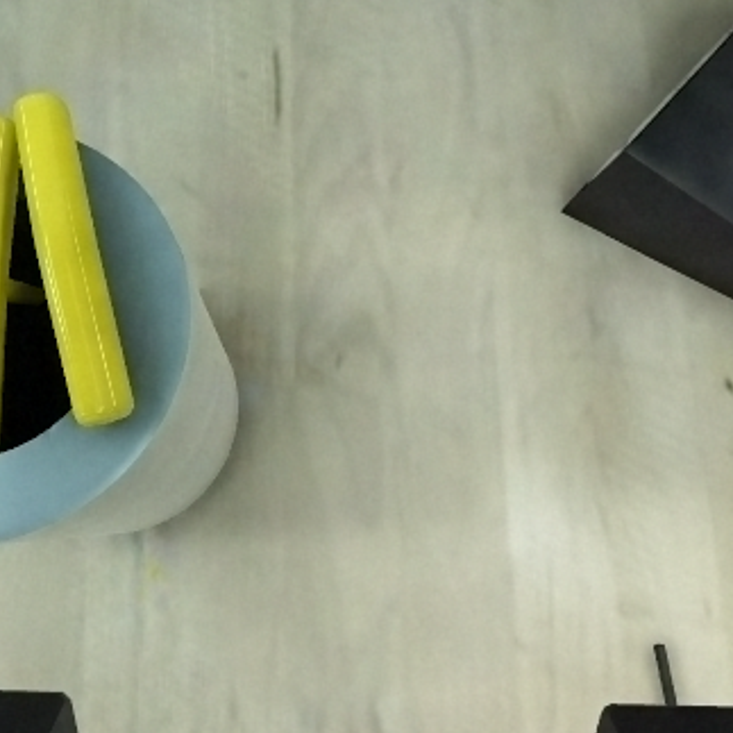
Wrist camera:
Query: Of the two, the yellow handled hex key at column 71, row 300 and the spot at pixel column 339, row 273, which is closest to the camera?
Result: the yellow handled hex key at column 71, row 300
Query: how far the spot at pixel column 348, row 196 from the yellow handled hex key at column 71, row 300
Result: roughly 20.9 centimeters
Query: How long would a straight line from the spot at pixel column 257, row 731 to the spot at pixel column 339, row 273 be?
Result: roughly 18.6 centimeters
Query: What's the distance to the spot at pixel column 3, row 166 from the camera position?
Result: roughly 17.6 centimeters
